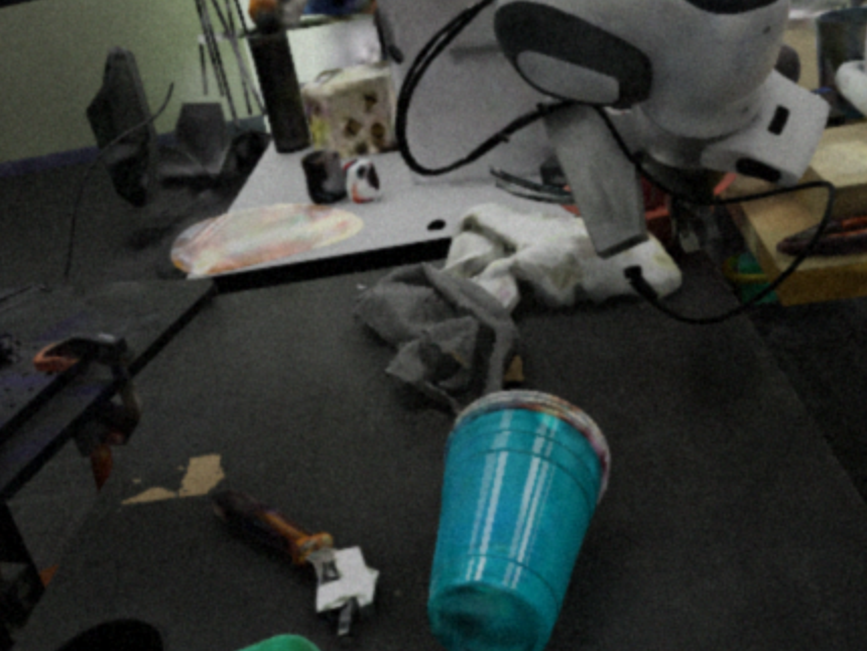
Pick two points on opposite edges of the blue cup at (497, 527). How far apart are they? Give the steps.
Real size ~ 7.7 cm
Edge pixels: (439, 521), (584, 537)
Size in the image = sqrt((584 - 439)**2 + (537 - 521)**2) = 146 px
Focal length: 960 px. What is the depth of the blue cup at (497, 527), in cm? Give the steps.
Distance from the camera = focal length * real size / size in the image = 960 * 7.7 / 146 = 50.6 cm
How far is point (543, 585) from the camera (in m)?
0.460
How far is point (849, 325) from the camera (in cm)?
214.6
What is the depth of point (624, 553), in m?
0.537
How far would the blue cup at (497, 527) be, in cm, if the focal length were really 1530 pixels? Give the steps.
Distance from the camera = focal length * real size / size in the image = 1530 * 7.7 / 146 = 80.7 cm
